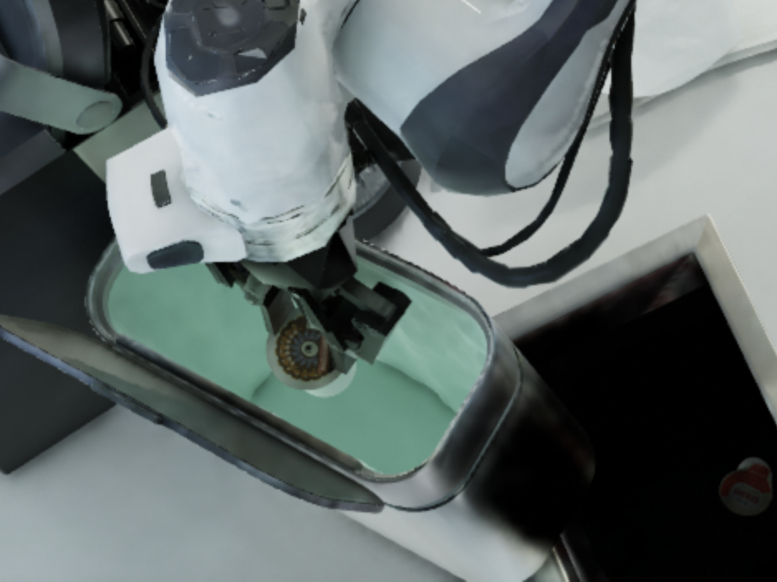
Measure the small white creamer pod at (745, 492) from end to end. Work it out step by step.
Physical size ≈ 3.8 cm
Opposite edges: (745, 459), (745, 515)
Size in pixels = 515 - 459 = 56 px
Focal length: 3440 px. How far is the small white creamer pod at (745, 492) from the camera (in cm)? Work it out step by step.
Depth = focal length · physical size / size in pixels = 3440 · 3.8 / 56 = 233.4 cm
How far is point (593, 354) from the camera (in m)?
2.391
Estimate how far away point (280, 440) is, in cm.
189.7
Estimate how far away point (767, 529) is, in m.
2.327
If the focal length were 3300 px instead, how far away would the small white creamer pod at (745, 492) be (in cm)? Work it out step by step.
Depth = focal length · physical size / size in pixels = 3300 · 3.8 / 56 = 223.9 cm
